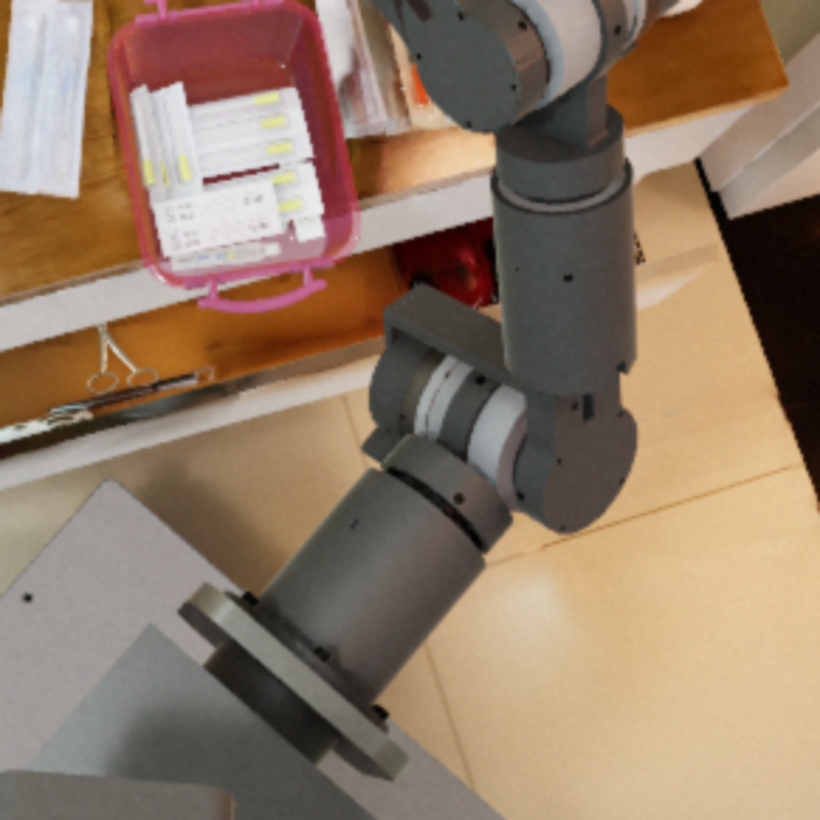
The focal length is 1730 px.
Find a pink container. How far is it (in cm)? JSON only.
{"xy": [291, 57], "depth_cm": 119.3}
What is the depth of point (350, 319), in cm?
153.9
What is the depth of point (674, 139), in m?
1.315
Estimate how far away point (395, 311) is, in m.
1.070
